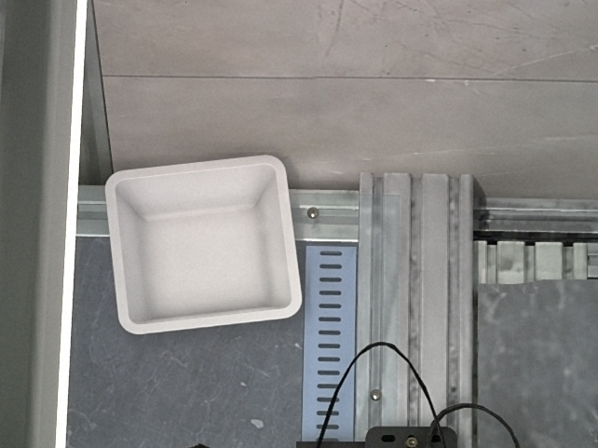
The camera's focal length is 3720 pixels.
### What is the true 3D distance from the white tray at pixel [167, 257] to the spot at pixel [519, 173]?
0.29 m.

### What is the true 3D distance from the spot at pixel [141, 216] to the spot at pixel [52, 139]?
0.97 m.

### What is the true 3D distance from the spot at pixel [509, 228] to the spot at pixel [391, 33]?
0.32 m.

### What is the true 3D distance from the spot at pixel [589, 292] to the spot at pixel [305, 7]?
0.39 m.

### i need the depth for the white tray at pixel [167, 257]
2.91 m.

